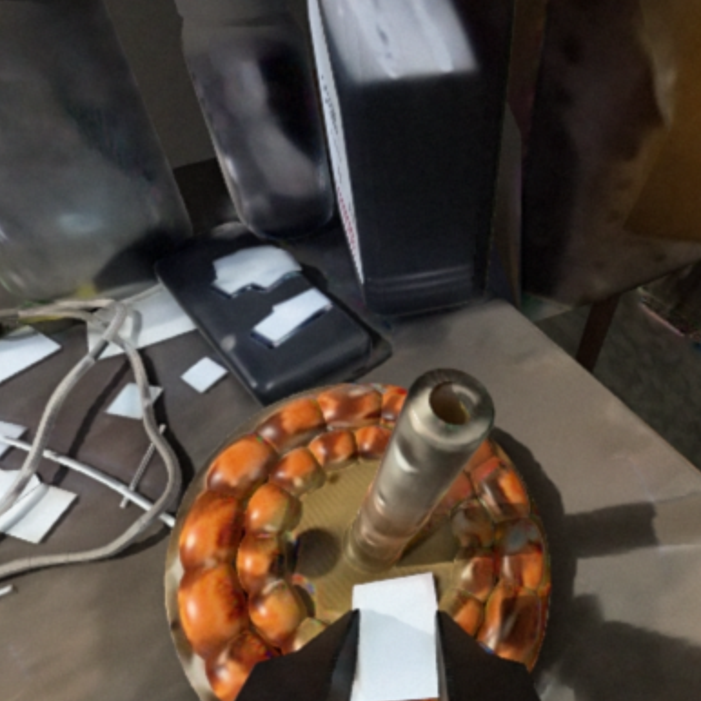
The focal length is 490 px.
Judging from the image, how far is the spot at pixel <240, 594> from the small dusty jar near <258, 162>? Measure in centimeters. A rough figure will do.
25
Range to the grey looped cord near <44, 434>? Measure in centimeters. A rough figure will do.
24
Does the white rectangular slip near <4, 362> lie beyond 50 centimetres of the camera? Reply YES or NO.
NO
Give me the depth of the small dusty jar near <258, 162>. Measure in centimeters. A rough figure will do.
32
